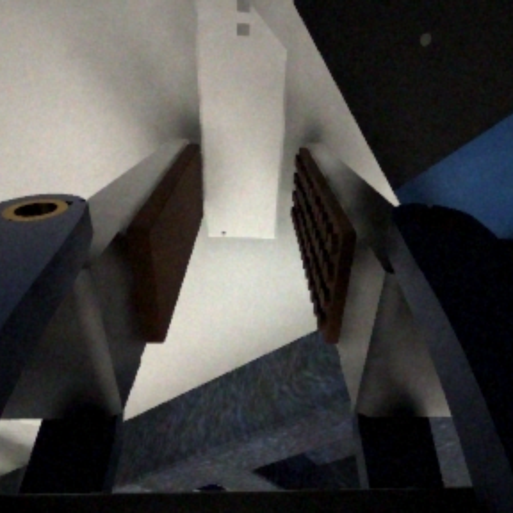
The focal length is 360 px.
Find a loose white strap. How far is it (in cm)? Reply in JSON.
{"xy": [259, 66], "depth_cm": 8.5}
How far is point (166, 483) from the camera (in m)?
0.150
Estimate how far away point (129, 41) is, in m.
0.085
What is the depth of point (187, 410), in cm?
15.8
